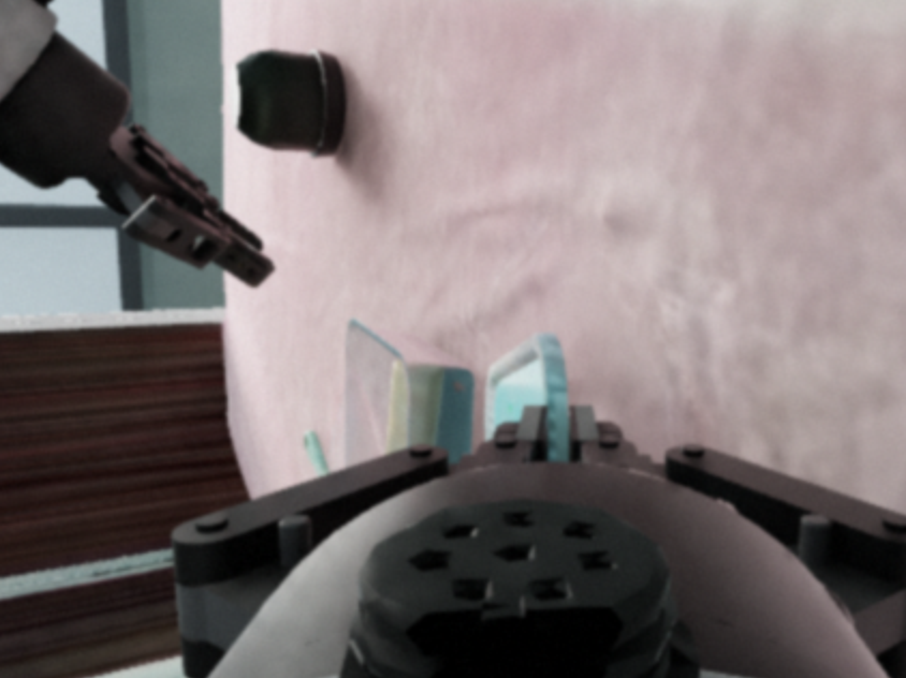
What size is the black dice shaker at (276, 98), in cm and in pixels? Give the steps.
Physical size ~ 7.3 cm
Edges: (276, 49), (276, 150)
Size in the image = 150 - 49 = 101 px
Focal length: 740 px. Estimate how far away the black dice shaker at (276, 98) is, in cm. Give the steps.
Depth = focal length * physical size / size in the image = 740 * 7.3 / 101 = 53.5 cm
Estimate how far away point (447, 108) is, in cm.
40.9
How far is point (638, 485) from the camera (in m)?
0.07
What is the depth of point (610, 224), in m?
0.28
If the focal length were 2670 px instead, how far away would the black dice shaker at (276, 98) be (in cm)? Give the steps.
Depth = focal length * physical size / size in the image = 2670 * 7.3 / 101 = 193.0 cm
